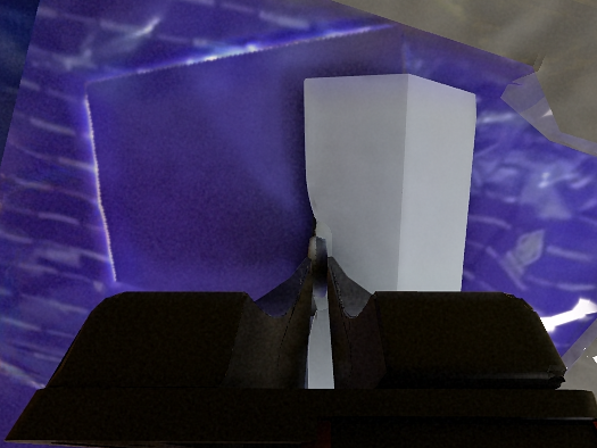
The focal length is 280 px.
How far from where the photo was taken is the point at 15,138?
19.5 centimetres

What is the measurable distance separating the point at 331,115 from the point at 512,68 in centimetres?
9.7

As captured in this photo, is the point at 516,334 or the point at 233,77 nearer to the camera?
the point at 516,334

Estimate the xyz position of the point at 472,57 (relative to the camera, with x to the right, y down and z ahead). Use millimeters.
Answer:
(92, -87, 142)

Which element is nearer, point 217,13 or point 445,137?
point 445,137

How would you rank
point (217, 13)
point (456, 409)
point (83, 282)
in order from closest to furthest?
point (456, 409)
point (217, 13)
point (83, 282)

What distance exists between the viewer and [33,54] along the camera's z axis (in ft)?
0.616

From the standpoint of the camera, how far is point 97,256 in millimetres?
194

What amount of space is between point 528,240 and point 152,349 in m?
0.201

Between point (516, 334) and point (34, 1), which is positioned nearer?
point (516, 334)

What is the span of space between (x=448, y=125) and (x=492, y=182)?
0.163ft

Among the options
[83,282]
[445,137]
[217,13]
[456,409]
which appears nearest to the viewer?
[456,409]

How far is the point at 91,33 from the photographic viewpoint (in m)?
0.182

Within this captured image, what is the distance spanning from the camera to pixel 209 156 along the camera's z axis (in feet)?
0.581

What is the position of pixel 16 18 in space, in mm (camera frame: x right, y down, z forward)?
(-187, -136, 213)

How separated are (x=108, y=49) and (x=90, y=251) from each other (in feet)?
0.410

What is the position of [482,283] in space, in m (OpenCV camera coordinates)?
(0.118, 0.038, 0.163)

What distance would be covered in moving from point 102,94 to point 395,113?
17.3cm

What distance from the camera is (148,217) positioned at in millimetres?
187

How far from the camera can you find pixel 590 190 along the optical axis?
0.145 meters

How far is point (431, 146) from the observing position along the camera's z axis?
0.451 ft

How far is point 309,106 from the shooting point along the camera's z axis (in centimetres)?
14.6

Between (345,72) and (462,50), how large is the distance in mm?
62
